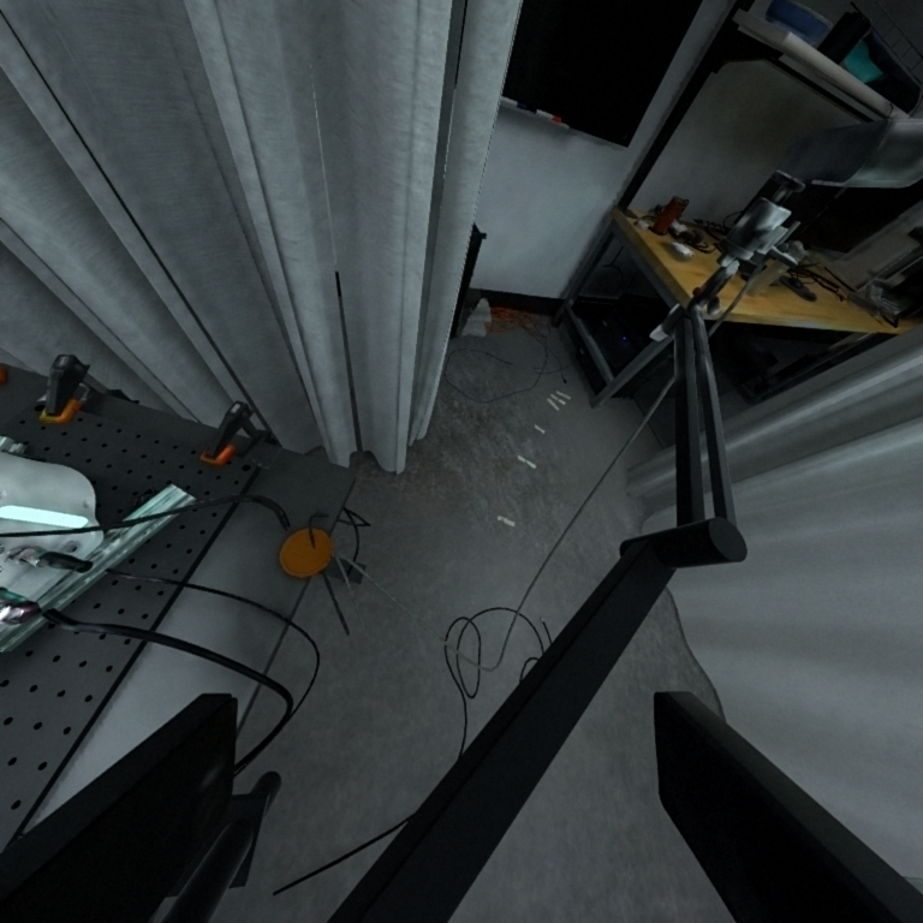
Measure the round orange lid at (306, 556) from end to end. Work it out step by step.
True size ≈ 6.7 cm
Edges: (306, 528), (306, 576)
Size in pixels = 576 − 528 = 48 px
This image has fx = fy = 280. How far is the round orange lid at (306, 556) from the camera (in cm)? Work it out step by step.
Depth = focal length × true size / size in pixels = 280 × 6.7 / 48 = 39.1 cm
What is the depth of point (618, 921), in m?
0.919
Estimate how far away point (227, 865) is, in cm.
23.9
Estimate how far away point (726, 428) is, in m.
1.239
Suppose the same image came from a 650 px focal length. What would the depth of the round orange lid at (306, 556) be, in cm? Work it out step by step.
Depth = focal length × true size / size in pixels = 650 × 6.7 / 48 = 90.7 cm
